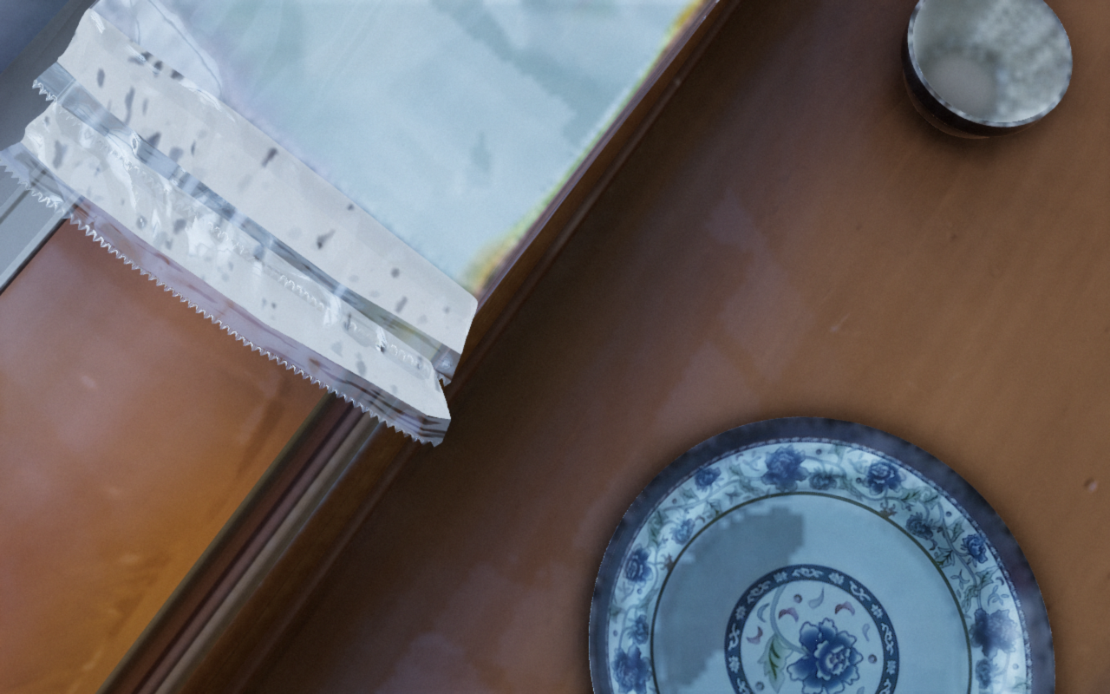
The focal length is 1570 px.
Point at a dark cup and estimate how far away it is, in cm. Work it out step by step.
Position in the image: (950, 54)
Edge pixels: (902, 69), (1071, 69)
Size in the image = 1071 - 902 = 169 px
Physical size: about 6.1 cm
Distance = focal length * physical size / size in the image = 1570 * 6.1 / 169 = 56.7 cm
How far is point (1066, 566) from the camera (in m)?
0.533
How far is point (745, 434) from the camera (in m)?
0.514
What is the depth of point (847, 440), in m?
0.521
